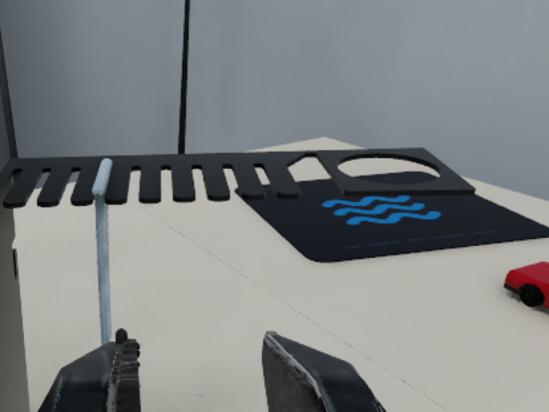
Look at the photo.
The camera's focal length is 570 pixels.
Of the spot at (261, 326) and the spot at (99, 9), is the latter farther from the camera? yep
What's the range from the camera to the spot at (87, 306)? 16.7 inches
What depth would a depth sensor at the camera report for the spot at (285, 214)? 24.9 inches
Can you tell how far the spot at (420, 192) is from the camera? 6.9 inches
Find the depth of the spot at (501, 390). 15.2 inches
Please report the distance between the lens and the spot at (519, 339). 17.5 inches
